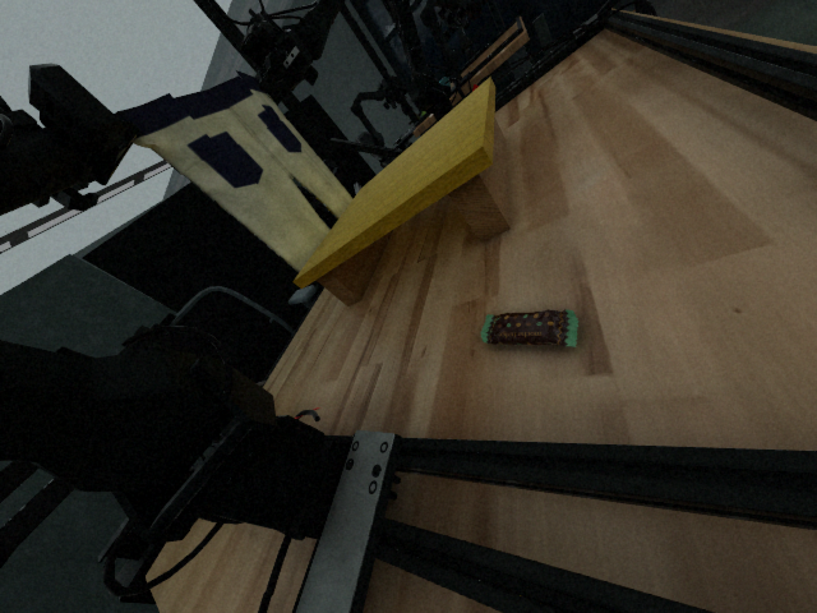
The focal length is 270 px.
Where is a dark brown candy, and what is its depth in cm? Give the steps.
Position in the image: (506, 330)
Opposite edges: (484, 325), (576, 328)
Span in pixels = sqrt((576 - 484)^2 + (328 - 325)^2) = 92 px
Physical span: about 7.4 cm
Depth = focal length * physical span / span in pixels = 270 * 7.4 / 92 = 21.7 cm
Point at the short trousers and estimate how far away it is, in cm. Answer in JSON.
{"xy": [238, 150], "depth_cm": 45.6}
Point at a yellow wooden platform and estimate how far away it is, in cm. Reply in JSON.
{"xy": [439, 162], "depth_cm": 31.8}
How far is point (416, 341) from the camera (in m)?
0.307
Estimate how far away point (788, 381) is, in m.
0.116
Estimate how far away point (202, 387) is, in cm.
17.4
